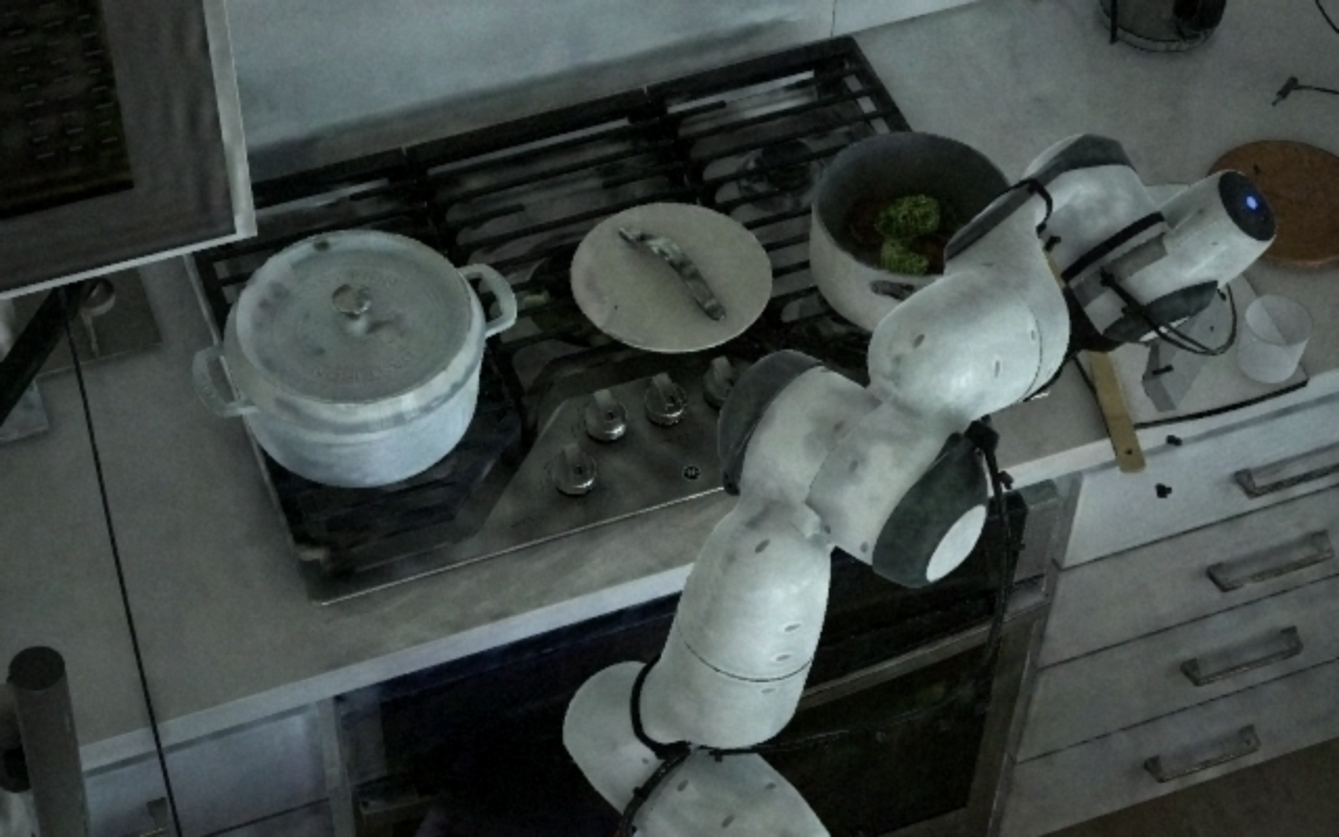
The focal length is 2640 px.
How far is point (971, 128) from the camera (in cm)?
288.6
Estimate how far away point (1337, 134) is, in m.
2.894
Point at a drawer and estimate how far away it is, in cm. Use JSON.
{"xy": [1306, 693], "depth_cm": 324.5}
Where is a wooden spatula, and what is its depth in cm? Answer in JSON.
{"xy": [1114, 425], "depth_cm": 259.9}
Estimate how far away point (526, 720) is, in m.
2.613
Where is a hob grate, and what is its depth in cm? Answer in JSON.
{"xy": [676, 91], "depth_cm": 284.5}
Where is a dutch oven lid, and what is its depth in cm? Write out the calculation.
Location: (308, 321)
Endpoints: (224, 331), (484, 331)
Size in the image = 484 − 224 = 260 px
True size ≈ 24.0 cm
Distance = focal length × true size / size in the image = 2640 × 24.0 / 260 = 243.7 cm
